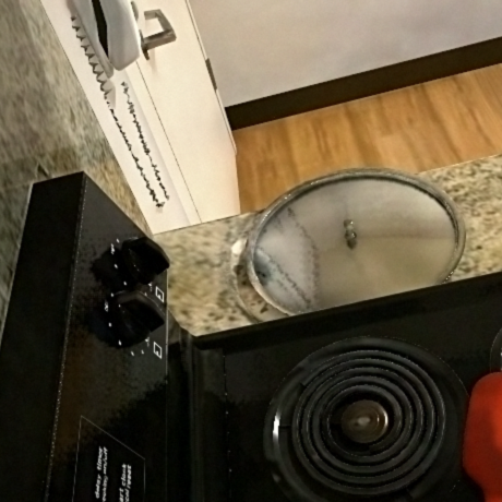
(1) Check whether the width of the range knob at column 140, row 324 is under 3 centimeters.
Solution: Nope
(2) How far away does the range knob at column 140, row 324 sit from the point where this was shot? Use a full sentence.
Solution: The estimated depth of the range knob at column 140, row 324 from the camera is 64.9 centimeters.
(3) How far away from the viewer does the stove coil at column 372, row 491 sit? Use a full sentence.
Solution: The camera is separated from the stove coil at column 372, row 491 by 71.3 centimeters.
